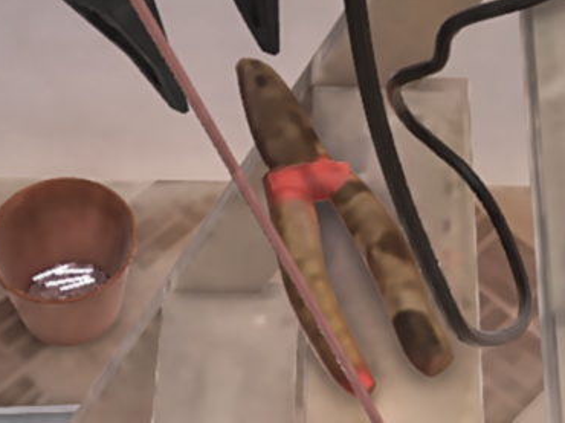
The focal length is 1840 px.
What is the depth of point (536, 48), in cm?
69.4
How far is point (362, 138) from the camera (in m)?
0.936
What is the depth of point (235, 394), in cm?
108.0
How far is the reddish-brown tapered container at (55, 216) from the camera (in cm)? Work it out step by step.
Physical size: about 13.9 cm
Opposite edges: (26, 186), (112, 321)
Apparent size = sqrt((112 - 26)^2 + (321 - 186)^2) = 160 px
Distance from the camera = focal length * physical size / apparent size = 1840 * 13.9 / 160 = 159.8 cm
